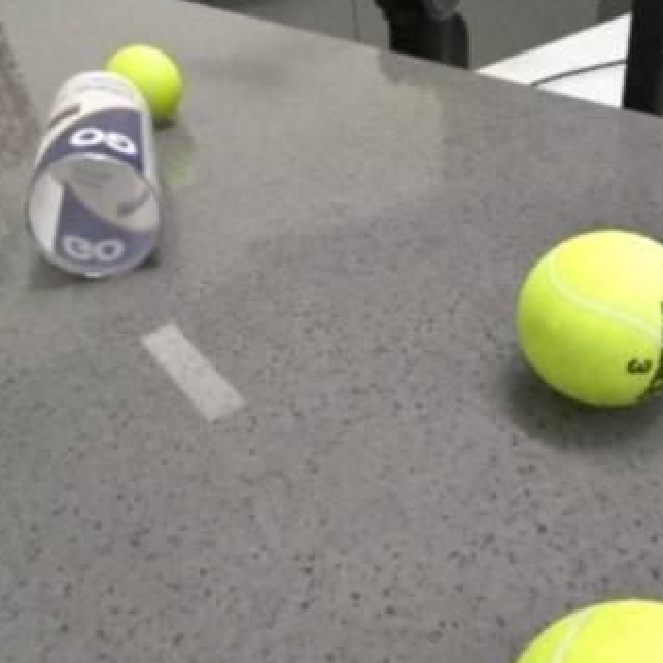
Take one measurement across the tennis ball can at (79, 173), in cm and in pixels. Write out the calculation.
Actual size ≈ 6.9 cm
Edge pixels: (33, 173), (158, 173)
Apparent size = 158 - 33 = 125 px
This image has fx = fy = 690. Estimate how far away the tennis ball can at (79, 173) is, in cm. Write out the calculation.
Depth = focal length × actual size / apparent size = 690 × 6.9 / 125 = 38.1 cm
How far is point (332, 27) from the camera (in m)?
1.576
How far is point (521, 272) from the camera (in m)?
0.362
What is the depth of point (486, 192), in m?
0.443
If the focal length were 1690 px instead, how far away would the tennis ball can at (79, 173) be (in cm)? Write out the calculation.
Depth = focal length × actual size / apparent size = 1690 × 6.9 / 125 = 93.3 cm
